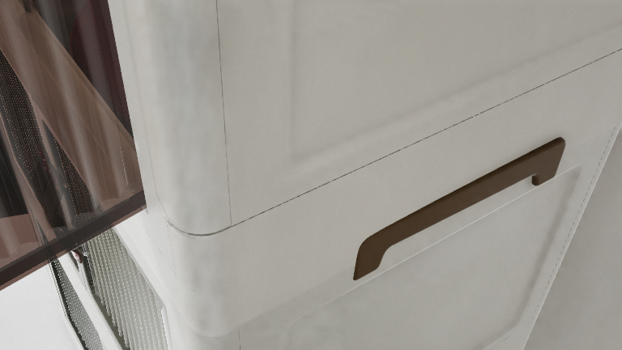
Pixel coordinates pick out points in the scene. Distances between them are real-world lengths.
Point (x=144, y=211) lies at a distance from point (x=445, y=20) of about 14cm.
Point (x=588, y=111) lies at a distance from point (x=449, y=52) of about 14cm.
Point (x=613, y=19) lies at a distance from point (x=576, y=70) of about 3cm.
